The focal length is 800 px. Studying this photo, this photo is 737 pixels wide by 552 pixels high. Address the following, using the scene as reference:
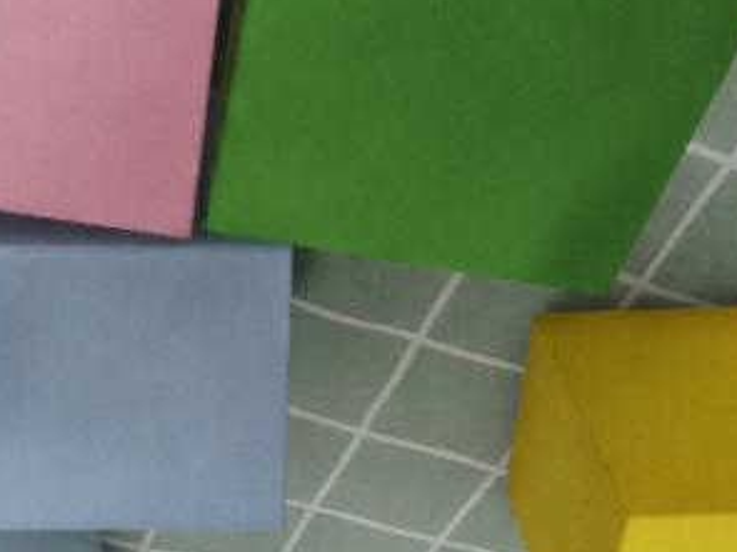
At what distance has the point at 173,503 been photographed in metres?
0.158

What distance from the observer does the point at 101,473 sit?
0.496 feet

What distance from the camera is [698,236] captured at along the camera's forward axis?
22.6 centimetres

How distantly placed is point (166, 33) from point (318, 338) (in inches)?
5.25

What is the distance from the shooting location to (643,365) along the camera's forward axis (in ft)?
0.711

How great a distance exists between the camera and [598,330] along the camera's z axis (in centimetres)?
22.8

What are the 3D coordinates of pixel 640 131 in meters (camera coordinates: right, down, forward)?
(0.040, -0.022, 0.126)

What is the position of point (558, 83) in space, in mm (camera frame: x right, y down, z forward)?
(26, -28, 120)

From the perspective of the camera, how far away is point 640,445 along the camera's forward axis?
19.4 cm

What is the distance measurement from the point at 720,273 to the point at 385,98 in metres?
0.150

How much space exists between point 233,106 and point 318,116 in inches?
0.50

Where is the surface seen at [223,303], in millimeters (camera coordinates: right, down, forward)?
(-25, 5, 132)

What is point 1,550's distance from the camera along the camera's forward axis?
25.0 centimetres

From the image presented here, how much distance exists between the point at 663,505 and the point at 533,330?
65mm

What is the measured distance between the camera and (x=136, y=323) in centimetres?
13.2

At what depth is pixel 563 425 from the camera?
0.214m

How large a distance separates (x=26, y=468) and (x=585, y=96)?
119 millimetres
